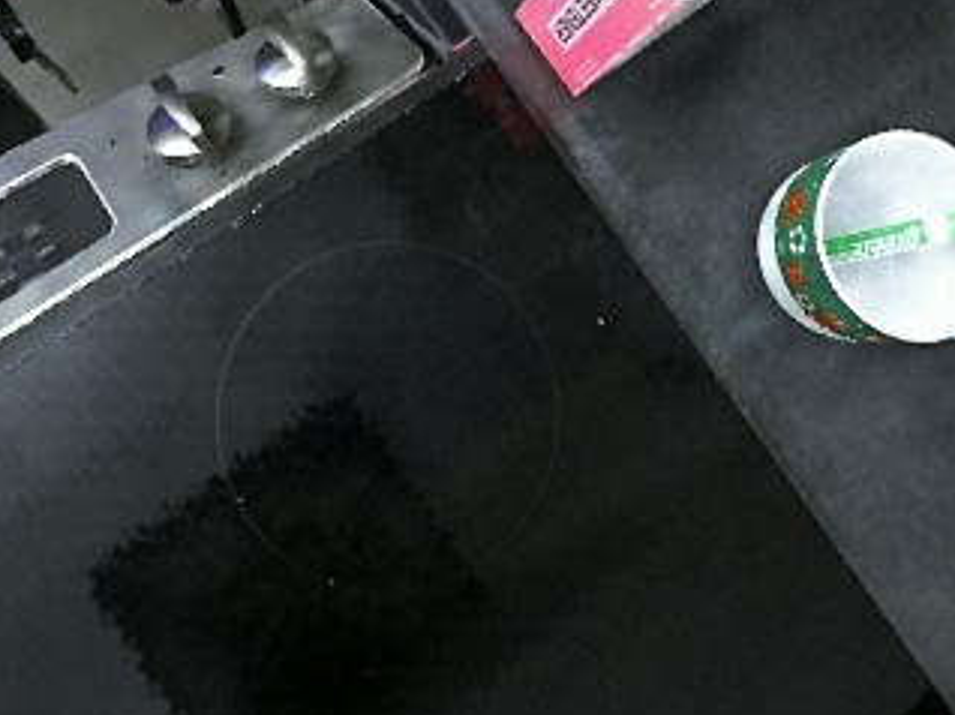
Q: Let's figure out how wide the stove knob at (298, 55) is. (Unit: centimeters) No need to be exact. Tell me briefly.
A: Probably around 5 centimetres.
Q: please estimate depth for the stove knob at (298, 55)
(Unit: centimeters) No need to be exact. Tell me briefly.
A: Maybe 52 centimetres.
